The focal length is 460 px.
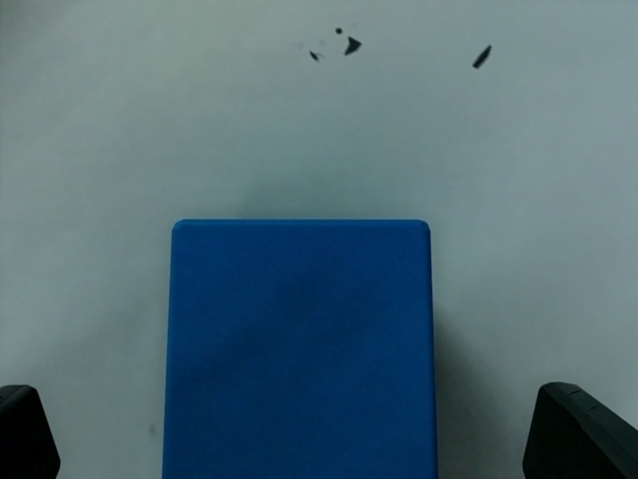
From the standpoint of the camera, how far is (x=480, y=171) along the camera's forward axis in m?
0.137

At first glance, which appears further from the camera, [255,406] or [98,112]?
[98,112]

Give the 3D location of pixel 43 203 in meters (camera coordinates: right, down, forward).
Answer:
(-0.082, -0.011, 0.136)

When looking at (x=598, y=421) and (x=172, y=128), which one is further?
(x=172, y=128)

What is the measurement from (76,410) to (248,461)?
0.075 metres

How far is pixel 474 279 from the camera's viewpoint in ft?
0.437

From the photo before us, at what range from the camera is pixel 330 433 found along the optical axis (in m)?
0.080

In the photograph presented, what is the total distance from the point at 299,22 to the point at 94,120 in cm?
7.0

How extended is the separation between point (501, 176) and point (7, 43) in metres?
0.158

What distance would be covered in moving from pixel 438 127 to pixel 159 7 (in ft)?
0.313

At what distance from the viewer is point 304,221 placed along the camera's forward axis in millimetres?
85

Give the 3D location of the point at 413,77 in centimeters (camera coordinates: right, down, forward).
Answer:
(2.9, -5.0, 14.1)

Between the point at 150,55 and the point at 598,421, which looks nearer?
the point at 598,421

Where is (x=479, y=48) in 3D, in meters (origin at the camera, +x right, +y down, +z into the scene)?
(0.050, -0.060, 0.143)

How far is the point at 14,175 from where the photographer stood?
0.137m

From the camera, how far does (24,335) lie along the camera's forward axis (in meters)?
0.131

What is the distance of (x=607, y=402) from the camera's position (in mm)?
129

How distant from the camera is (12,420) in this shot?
2.84 inches

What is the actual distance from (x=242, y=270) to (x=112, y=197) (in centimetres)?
7.3

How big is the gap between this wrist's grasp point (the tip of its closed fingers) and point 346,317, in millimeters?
22

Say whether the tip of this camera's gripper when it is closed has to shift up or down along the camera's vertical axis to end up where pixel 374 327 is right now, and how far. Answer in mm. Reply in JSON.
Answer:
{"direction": "up", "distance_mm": 17}

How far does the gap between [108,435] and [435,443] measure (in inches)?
3.71

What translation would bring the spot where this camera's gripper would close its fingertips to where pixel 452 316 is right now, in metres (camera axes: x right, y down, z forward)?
(0.044, -0.011, 0.051)

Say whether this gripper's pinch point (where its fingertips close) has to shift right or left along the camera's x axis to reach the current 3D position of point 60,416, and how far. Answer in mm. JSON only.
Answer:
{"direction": "left", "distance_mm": 67}

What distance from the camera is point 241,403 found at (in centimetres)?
8.1
